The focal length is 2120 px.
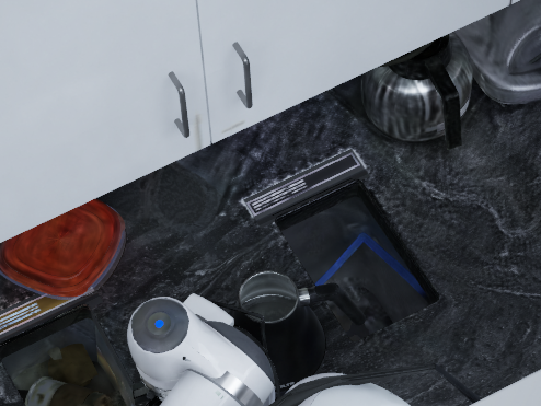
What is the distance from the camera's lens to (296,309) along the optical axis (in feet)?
9.264

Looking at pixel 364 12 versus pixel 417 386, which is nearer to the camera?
pixel 364 12

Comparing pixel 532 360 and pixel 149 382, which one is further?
pixel 532 360

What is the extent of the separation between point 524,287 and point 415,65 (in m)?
0.350

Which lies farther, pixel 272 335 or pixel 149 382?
pixel 272 335

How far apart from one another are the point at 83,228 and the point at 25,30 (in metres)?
0.811

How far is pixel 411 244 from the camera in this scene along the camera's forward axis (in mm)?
3047

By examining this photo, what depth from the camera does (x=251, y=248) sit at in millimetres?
3052

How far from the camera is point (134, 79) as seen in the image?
241.2cm

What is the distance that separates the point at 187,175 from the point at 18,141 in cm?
74.8

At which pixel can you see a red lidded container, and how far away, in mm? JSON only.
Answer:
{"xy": [108, 274], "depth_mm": 2991}

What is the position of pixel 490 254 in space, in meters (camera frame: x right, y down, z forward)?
(0.313, 0.073, 3.034)

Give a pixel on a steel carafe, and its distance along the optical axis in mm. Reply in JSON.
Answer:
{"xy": [435, 105], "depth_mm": 3057}

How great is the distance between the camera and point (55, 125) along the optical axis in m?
2.405

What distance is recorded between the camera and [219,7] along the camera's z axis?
238.7 cm

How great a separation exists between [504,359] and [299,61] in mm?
619

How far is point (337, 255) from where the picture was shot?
3390mm

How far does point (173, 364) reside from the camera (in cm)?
243.6

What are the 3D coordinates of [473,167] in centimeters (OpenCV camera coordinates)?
(29.7, -5.1, 311.3)
